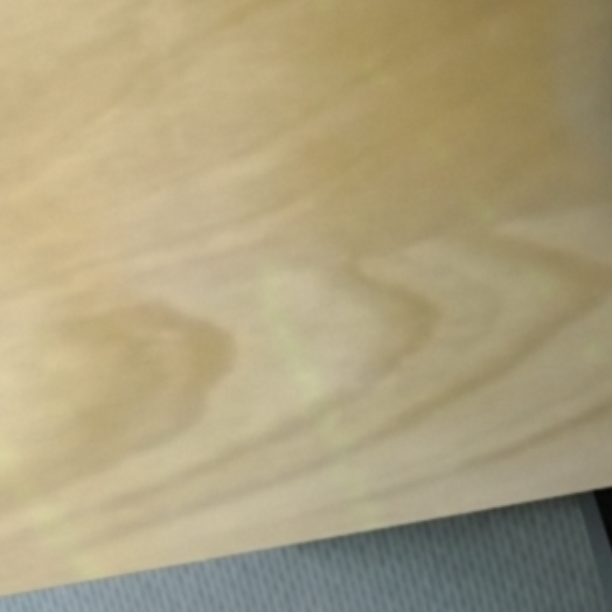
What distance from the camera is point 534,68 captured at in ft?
1.156

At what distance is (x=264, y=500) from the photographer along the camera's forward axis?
1.247ft

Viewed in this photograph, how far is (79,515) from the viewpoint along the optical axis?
0.384m

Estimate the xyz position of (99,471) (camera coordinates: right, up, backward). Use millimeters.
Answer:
(-50, -40, -381)

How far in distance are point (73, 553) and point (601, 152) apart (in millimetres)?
158

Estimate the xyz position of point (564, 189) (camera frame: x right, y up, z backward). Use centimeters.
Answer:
(5.7, 2.6, -35.8)

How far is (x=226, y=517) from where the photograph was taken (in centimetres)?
38.2

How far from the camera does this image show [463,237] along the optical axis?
0.362 metres

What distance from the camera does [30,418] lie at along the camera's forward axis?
379 mm

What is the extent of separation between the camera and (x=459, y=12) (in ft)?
1.149

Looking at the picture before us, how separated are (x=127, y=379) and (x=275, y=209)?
0.179 feet

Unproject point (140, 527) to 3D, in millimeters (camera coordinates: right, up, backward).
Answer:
(-40, -54, -384)

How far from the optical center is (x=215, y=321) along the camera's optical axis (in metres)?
0.370

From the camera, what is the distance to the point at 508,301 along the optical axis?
365 mm

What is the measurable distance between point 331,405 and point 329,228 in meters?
0.042
